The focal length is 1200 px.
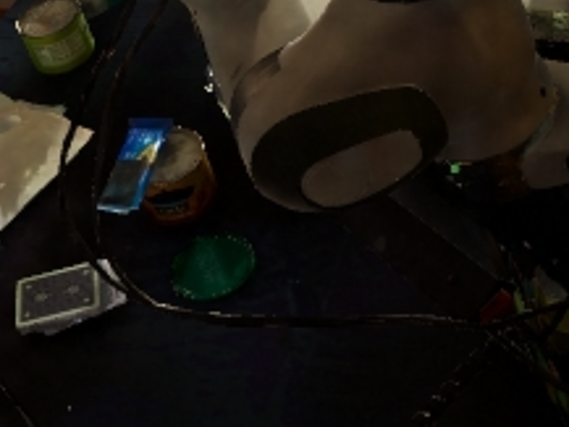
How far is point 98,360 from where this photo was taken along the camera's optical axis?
115.5 centimetres

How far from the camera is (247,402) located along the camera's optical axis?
3.561 feet

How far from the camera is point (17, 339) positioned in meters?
1.197

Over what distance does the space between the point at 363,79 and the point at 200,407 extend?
20.29 inches

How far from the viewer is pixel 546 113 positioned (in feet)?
2.348

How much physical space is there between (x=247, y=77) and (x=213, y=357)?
48.6 centimetres

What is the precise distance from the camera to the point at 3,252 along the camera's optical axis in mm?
1288

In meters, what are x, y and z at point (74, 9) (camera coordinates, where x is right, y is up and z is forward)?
(-0.261, 0.256, 1.475)

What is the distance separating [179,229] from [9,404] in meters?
0.255

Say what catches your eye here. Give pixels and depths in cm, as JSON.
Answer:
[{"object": "blue snack packet", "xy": [140, 150], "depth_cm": 123.6}]

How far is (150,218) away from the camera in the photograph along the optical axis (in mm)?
1268

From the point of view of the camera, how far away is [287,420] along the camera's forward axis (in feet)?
3.490

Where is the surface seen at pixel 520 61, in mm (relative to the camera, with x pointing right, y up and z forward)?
(127, 83, 676)

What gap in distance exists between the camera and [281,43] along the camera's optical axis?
2.271ft

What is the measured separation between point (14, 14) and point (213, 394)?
73.9cm
